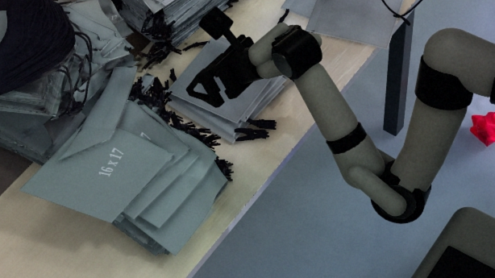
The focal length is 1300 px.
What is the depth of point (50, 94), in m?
2.33
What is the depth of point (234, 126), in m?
2.47
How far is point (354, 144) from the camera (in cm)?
206.2
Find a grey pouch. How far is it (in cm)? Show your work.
Pixel: (367, 13)
Edges: (316, 1), (397, 20)
Size in the image = sqrt((397 - 316)**2 + (20 - 1)**2) = 83 px
True size ~ 17.0 cm
Distance from the camera = focal length * true size / size in the image = 1300 * 17.0 / 83 = 266.3 cm
